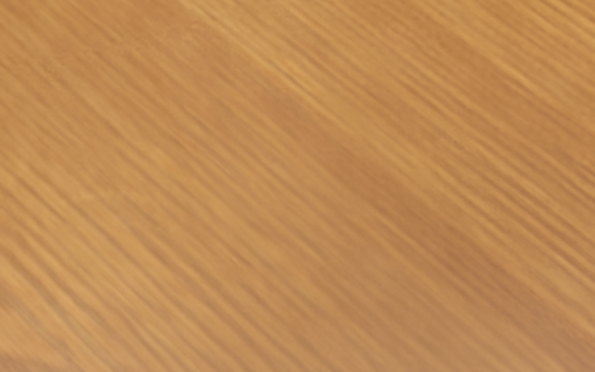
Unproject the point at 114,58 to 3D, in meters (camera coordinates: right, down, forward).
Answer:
(-0.050, -0.035, 0.409)

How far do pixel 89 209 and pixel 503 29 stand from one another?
0.120 m

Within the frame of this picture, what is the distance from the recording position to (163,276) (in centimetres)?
38.0

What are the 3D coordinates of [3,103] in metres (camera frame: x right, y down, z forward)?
(-0.081, -0.023, 0.409)

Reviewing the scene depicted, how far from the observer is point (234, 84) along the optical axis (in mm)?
400

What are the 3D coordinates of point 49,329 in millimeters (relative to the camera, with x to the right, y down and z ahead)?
(-62, 36, 379)

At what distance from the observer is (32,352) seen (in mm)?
377

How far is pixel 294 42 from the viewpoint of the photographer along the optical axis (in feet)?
1.322

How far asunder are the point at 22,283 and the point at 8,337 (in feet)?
0.048

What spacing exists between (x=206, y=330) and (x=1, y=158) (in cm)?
7.7

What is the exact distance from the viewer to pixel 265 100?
397 millimetres

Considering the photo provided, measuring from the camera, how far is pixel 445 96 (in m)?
0.389

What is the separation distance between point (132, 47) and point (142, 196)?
0.046 metres

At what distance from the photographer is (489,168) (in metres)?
0.379

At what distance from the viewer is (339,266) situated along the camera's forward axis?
0.374 metres

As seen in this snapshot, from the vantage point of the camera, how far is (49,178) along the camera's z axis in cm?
39.7
